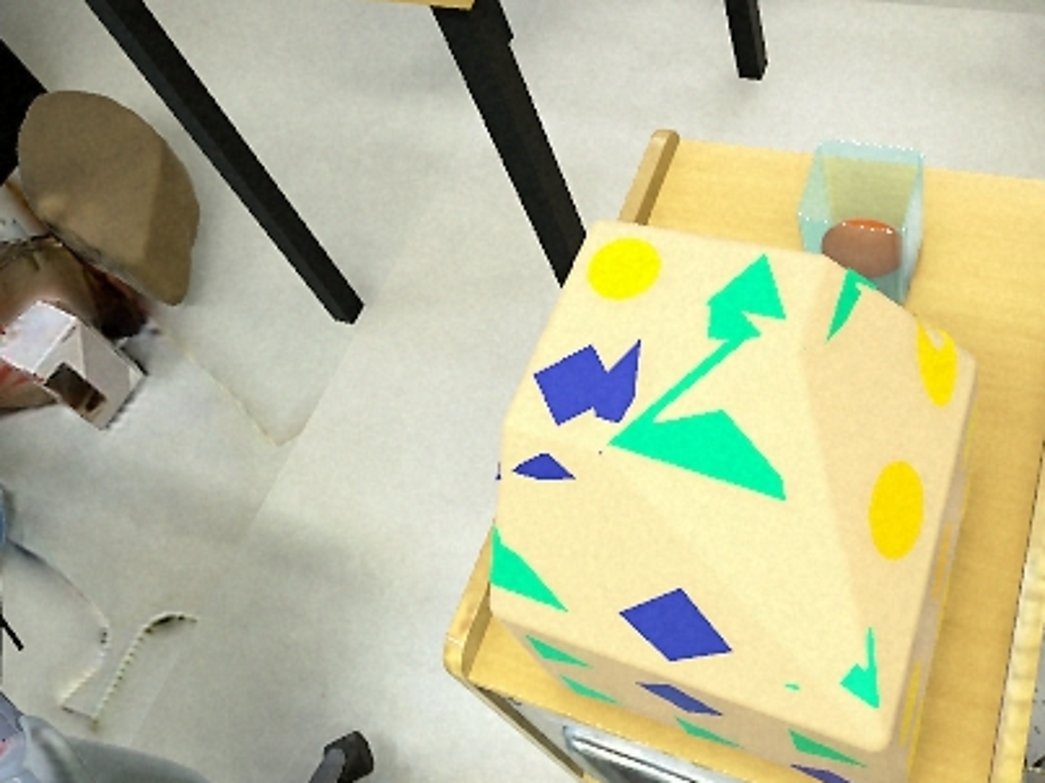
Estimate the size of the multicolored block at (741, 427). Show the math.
Physical size: about 22.5 cm
Edges: (679, 728), (780, 246)
Size in pixels = sqrt((780 - 679)^2 + (728 - 246)^2) = 492 px
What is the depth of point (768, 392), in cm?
45.8
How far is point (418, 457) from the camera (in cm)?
186.9
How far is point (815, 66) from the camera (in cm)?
213.3
